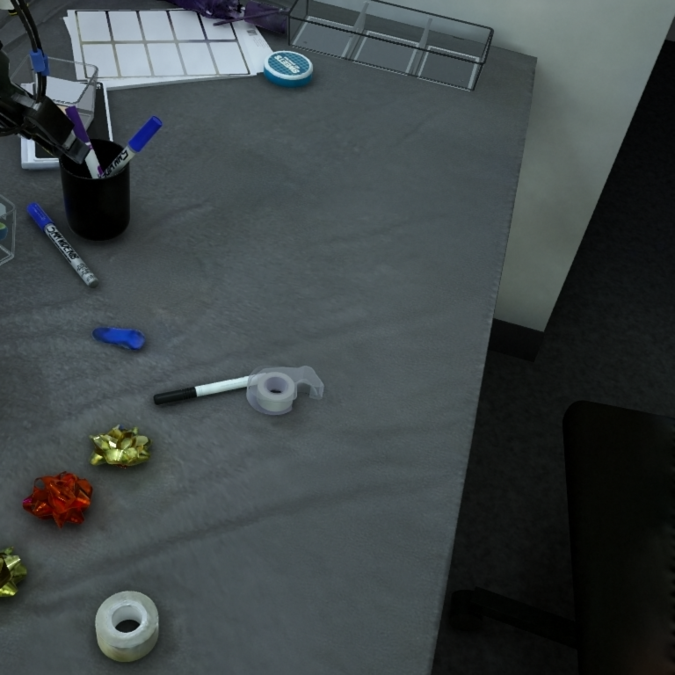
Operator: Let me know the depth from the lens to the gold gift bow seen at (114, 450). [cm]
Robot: 94
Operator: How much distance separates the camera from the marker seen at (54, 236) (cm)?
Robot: 116
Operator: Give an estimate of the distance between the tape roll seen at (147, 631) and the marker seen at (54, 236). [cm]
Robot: 55
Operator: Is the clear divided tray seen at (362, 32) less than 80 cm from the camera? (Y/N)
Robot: N
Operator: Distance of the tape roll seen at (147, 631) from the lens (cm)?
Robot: 81
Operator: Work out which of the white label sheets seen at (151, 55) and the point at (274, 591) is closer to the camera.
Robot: point at (274, 591)
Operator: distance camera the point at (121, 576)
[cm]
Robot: 87
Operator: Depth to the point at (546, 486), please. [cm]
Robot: 192
